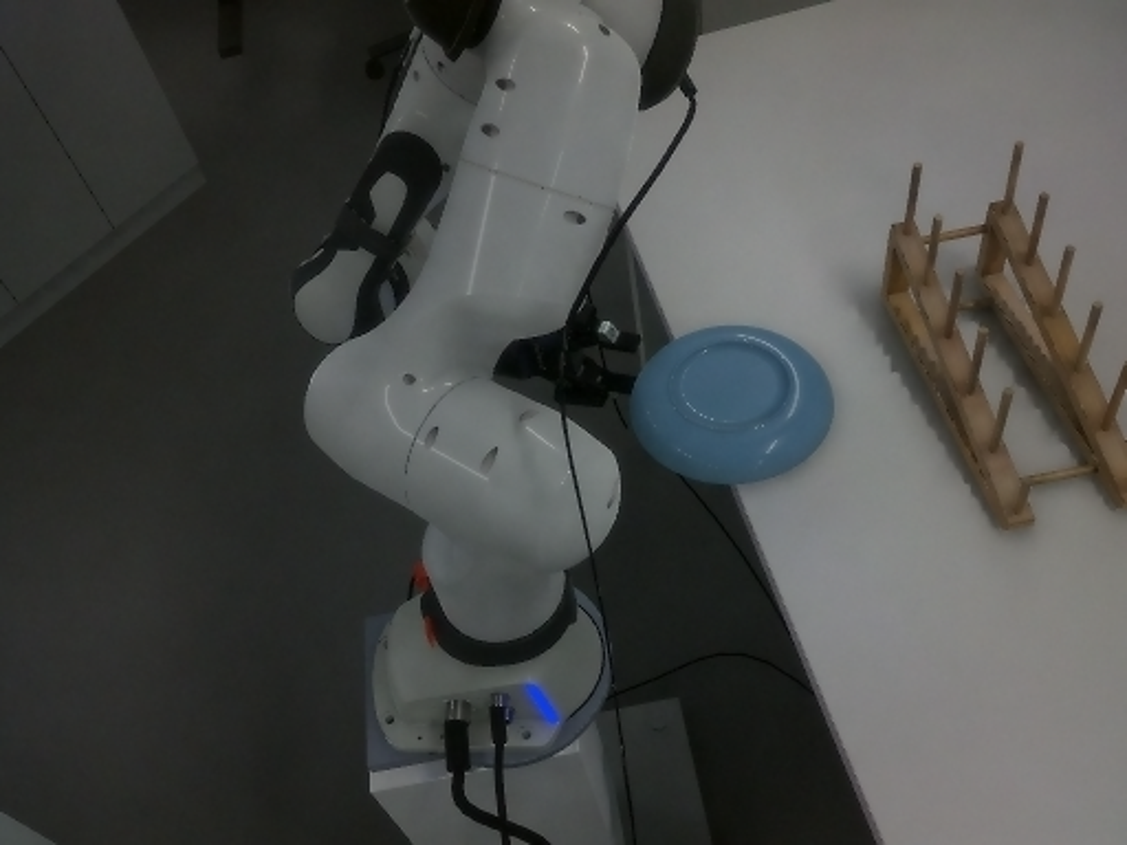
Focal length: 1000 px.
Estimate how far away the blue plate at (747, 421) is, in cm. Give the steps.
Real size ≈ 19.5 cm
Opposite edges: (629, 404), (834, 404)
Size in pixels = 834 − 629 = 205 px
Depth = focal length × real size / size in pixels = 1000 × 19.5 / 205 = 95.1 cm
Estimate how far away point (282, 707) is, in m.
1.69
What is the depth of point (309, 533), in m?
1.92
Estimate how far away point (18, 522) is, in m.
2.05
